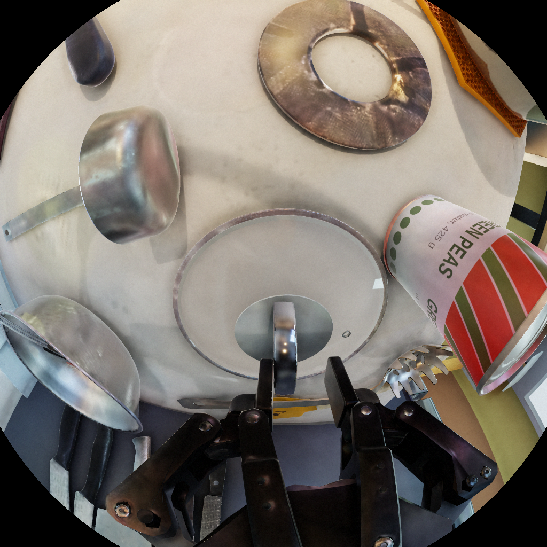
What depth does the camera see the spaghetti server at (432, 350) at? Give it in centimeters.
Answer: 20.0 centimeters.
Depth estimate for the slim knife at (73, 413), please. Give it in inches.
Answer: 6.9 inches.
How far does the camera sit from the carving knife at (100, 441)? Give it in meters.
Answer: 0.164 meters.
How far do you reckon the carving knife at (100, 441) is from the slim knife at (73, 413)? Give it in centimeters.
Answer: 6.6 centimeters.
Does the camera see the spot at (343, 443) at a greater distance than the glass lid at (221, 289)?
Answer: No.
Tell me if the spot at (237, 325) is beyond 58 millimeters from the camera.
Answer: Yes.
